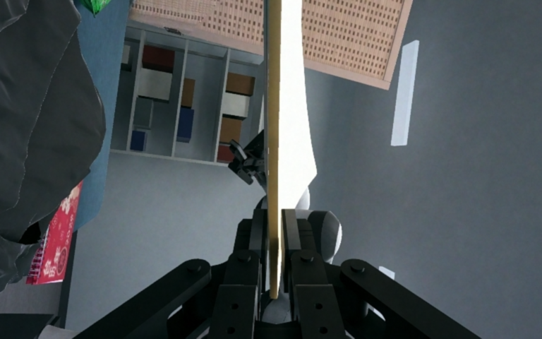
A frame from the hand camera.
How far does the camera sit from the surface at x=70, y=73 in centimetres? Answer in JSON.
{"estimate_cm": 46.3}
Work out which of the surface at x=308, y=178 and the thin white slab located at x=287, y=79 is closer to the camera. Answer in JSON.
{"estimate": "thin white slab located at x=287, y=79"}
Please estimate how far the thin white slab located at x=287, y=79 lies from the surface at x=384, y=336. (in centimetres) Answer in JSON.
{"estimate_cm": 15.7}
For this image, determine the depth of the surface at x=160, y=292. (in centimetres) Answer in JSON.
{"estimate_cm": 12.0}
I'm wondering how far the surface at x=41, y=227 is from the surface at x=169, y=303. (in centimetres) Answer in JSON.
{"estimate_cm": 44.0}
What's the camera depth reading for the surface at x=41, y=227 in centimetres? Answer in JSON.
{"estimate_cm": 46.5}
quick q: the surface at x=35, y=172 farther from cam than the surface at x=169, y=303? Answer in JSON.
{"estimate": true}
